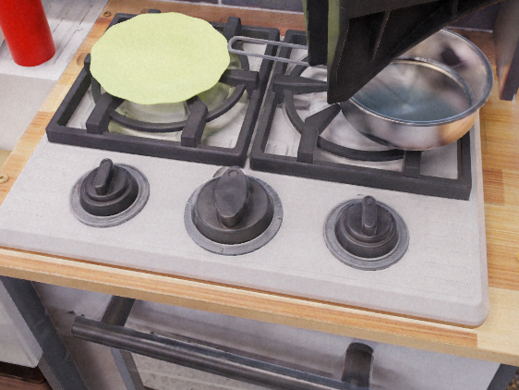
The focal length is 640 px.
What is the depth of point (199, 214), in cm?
36.8
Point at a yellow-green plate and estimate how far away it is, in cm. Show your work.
Position in the image: (140, 70)
Edges: (90, 63), (228, 54)
Size in the image = √((228 - 90)² + (63 - 54)²) = 138 px
Real size ≈ 9.6 cm
Depth = focal length · real size / size in the image = 640 · 9.6 / 138 = 44.5 cm
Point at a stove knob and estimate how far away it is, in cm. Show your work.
Position in the image: (372, 226)
Edges: (345, 208), (388, 252)
Size in the image = √((388 - 345)² + (252 - 208)²) = 62 px
Real size ≈ 3.4 cm
Depth = focal length · real size / size in the image = 640 · 3.4 / 62 = 35.1 cm
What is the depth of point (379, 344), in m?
0.375
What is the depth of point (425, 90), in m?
0.423
